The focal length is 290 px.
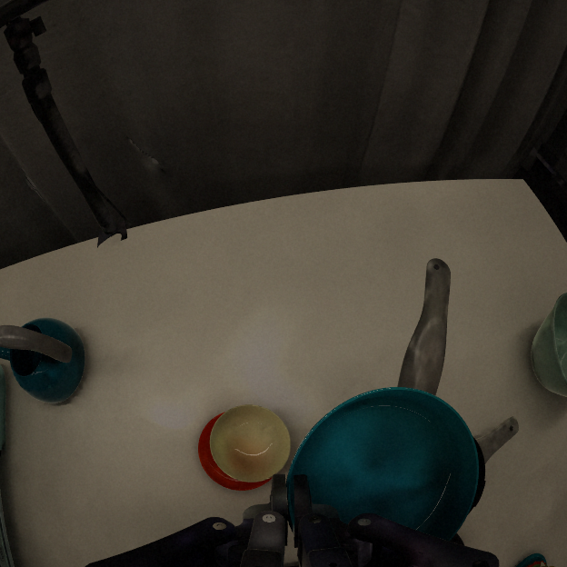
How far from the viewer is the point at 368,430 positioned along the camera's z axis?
158mm

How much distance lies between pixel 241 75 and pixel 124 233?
36.5 centimetres

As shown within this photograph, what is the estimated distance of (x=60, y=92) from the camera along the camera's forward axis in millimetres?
372

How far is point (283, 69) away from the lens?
445mm

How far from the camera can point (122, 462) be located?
27.4cm

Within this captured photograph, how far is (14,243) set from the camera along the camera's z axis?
59.0 centimetres

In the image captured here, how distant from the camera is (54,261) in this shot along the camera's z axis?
16.05 inches

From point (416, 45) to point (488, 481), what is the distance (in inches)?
29.36

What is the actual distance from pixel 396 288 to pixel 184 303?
0.957ft

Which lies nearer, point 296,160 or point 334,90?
point 334,90

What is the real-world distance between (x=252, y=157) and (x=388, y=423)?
0.633m

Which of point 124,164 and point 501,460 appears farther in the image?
point 124,164

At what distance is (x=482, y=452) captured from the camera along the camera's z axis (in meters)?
0.220

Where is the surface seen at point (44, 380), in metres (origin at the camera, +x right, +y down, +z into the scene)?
(-0.292, 0.118, 0.260)

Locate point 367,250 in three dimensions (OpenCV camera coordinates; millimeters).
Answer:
(124, -49, 420)

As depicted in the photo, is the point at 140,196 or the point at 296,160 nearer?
the point at 296,160

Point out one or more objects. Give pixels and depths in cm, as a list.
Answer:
- small cream bowl (240, 449): 28.3 cm
- teal kettle (36, 357): 32.4 cm

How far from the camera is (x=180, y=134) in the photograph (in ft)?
1.787
